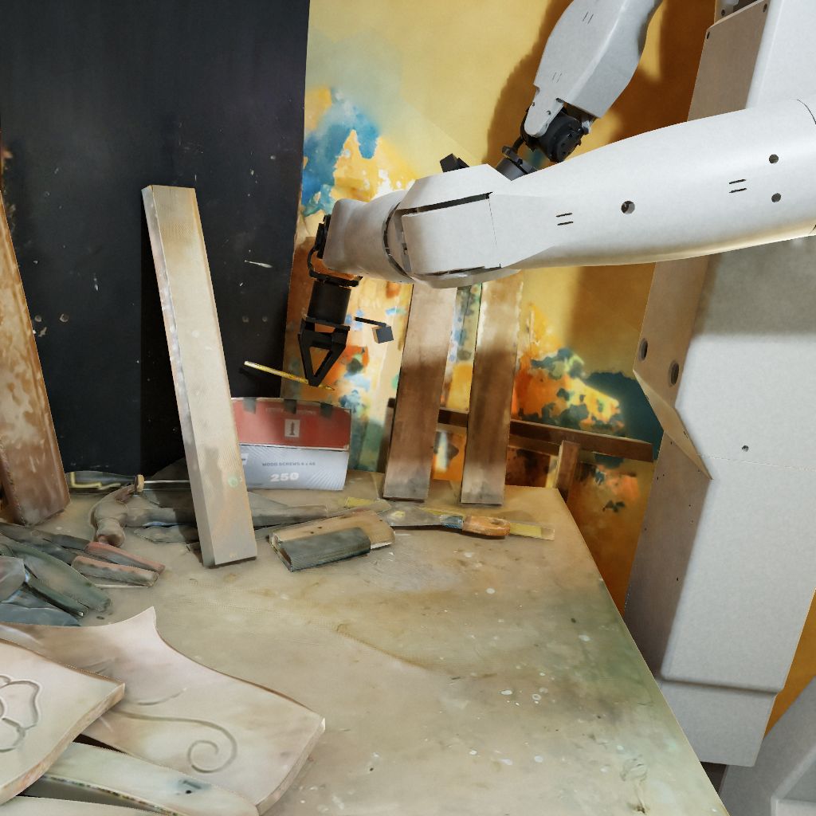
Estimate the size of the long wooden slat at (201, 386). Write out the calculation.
Physical size ≈ 49.1 cm
Edge pixels: (168, 186), (231, 561)
Size in the image = √((231 - 168)² + (561 - 186)²) = 380 px
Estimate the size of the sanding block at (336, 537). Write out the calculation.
Physical size ≈ 15.8 cm
Edge pixels: (275, 552), (388, 525)
Size in the image = √((388 - 275)² + (552 - 525)²) = 116 px
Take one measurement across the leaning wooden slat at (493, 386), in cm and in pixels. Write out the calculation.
Physical size ≈ 6.8 cm
Edge pixels: (471, 384), (513, 388)
Size in the image = √((513 - 471)² + (388 - 384)²) = 42 px
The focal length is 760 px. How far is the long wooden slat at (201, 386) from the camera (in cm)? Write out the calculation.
Depth = focal length · physical size / size in the image = 760 · 49.1 / 380 = 98.2 cm
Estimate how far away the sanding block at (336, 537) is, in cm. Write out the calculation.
Depth = focal length · physical size / size in the image = 760 · 15.8 / 116 = 103.5 cm
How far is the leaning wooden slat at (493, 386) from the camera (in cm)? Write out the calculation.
Depth = focal length · physical size / size in the image = 760 · 6.8 / 42 = 123.0 cm
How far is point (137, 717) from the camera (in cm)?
63.1
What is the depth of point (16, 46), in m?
0.864
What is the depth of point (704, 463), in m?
0.855
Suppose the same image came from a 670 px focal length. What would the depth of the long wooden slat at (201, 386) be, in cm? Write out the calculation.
Depth = focal length · physical size / size in the image = 670 · 49.1 / 380 = 86.6 cm
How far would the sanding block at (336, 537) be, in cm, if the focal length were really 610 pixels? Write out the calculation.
Depth = focal length · physical size / size in the image = 610 · 15.8 / 116 = 83.1 cm
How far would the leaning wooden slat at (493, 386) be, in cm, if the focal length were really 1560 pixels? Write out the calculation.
Depth = focal length · physical size / size in the image = 1560 · 6.8 / 42 = 252.6 cm
